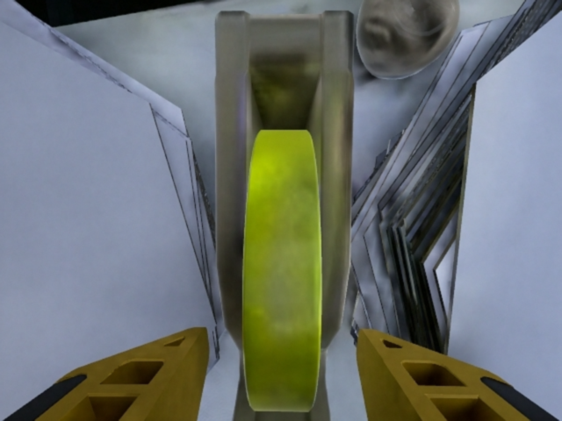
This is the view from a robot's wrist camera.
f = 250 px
From the lens, the point at (285,109) is about 15.0 cm away.
Along the camera's viewing axis, the yellow tape roll at (289,274) is 6.6 cm out.
The vector from the point at (285,109) to the yellow tape roll at (289,274) has a length of 11.5 cm.
Of the point at (536,360) and the point at (158,238), the one in front from the camera's view is the point at (536,360).
The depth of the point at (185,179) is 16.1 cm.
The range from the camera to the point at (131,103) is 15.7 cm.
In this image, the depth of the point at (20,280) is roughly 16.4 cm.
